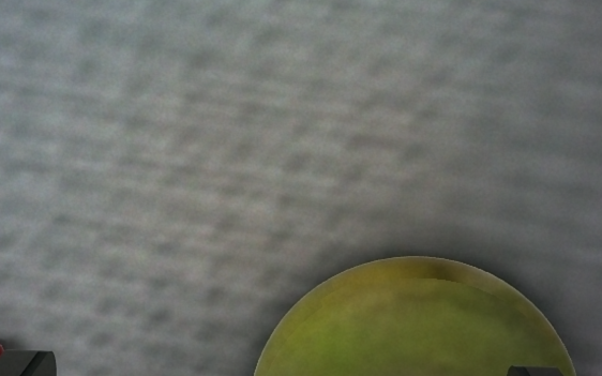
Query: Tell me if point column 396, row 350 is beyond 10 in from the camera. Return a boolean.
Result: false
Query: depth of point column 517, row 324
Report lengths in inches. Just the number.
Result: 7.3
Query: camera to point column 350, row 327 distance pls
Report lengths in inches. Just the number.
Result: 7.3
Query: Compute the depth of point column 301, row 369 in camera coordinates. Report lengths in inches. Just the number.
Result: 7.4
Query: Tell which is farther away: point column 17, row 373 or point column 421, row 344.
Result: point column 421, row 344
